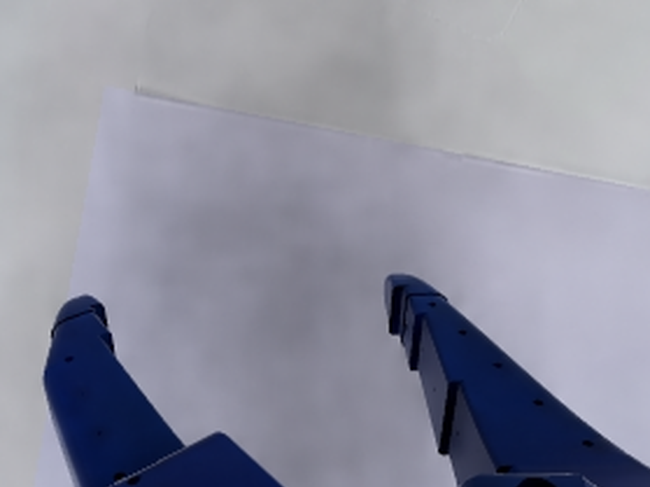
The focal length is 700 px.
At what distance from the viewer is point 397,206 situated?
21.3 centimetres

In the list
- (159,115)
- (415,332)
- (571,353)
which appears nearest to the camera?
(415,332)

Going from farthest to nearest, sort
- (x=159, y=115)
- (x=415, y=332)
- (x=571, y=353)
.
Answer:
(x=571, y=353) > (x=159, y=115) > (x=415, y=332)

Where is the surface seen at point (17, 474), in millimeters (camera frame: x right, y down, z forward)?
(-93, 69, 204)

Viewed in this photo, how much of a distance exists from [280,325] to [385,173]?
0.182 feet

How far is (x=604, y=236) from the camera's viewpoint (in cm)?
22.1

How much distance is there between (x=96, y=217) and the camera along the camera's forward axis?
20.2 cm

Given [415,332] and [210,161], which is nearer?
[415,332]

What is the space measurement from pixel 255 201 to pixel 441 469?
10.0cm

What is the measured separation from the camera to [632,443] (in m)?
0.226

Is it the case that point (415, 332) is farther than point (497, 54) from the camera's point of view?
No

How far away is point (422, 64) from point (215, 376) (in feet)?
0.371

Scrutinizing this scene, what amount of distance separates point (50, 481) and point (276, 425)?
0.070 meters

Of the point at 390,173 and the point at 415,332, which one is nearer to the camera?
the point at 415,332

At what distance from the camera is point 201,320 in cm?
20.8

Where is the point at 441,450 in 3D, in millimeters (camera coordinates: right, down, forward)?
(20, 36, 123)

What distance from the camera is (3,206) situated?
19.8 cm

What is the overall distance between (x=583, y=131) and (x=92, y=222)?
15.1 centimetres

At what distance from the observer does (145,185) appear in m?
0.203

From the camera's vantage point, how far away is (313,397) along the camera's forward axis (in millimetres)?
213

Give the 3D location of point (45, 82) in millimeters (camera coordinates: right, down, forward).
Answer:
(-83, -47, 198)

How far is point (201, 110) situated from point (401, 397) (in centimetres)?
10.6

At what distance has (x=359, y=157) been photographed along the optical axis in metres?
0.210
